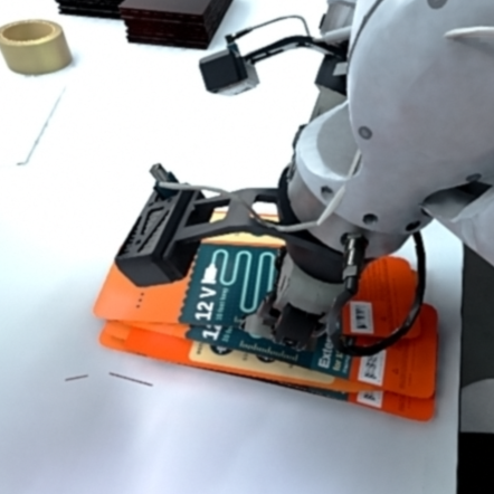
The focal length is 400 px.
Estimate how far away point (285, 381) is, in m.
0.343
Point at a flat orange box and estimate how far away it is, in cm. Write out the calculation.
Pixel: (135, 341)
Opposite edges: (126, 338), (352, 392)
Span in the image = √((352 − 126)² + (392 − 338)²) = 232 px
Actual span ≈ 20.3 cm
Distance = focal length × actual span / span in the image = 400 × 20.3 / 232 = 35.0 cm
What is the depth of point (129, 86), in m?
0.651
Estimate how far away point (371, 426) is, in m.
0.336
